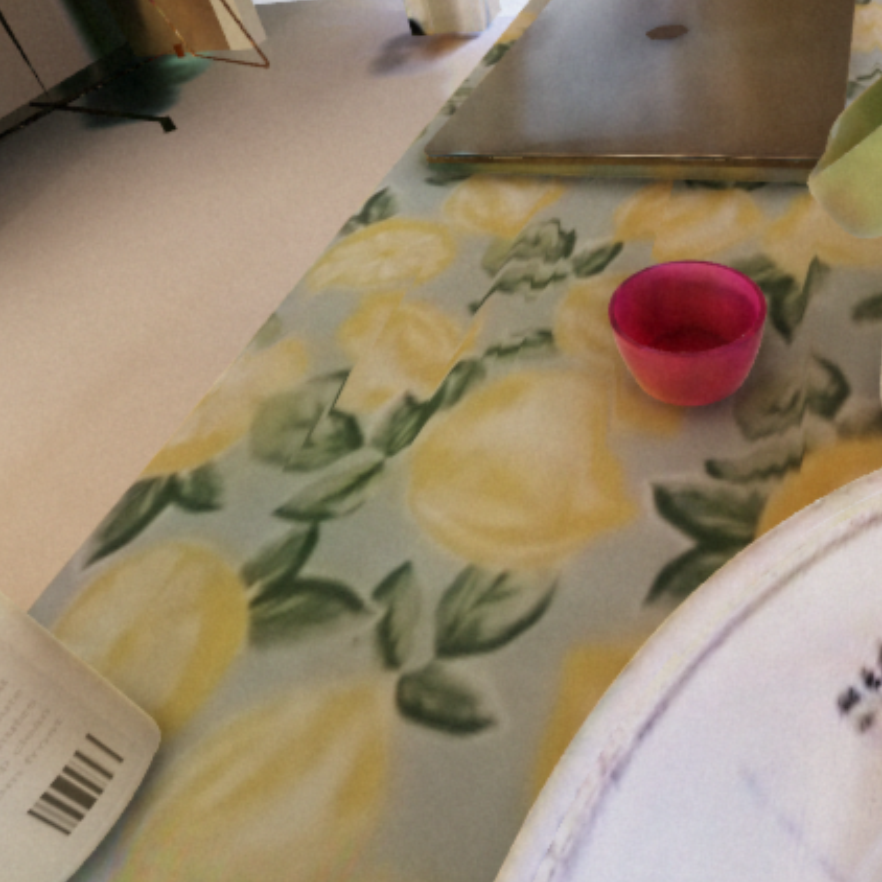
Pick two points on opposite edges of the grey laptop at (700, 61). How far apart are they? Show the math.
Actual size ≈ 24.1 cm
Edges: (503, 56), (848, 66)
Size in the image = √((848 - 503)² + (66 - 56)²) = 345 px
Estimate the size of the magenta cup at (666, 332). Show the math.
Actual size ≈ 5.4 cm
Edges: (612, 332), (762, 332)
Size in the image = 762 - 612 = 150 px
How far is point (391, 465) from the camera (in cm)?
30.2
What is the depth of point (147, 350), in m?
1.71
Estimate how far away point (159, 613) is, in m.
0.27
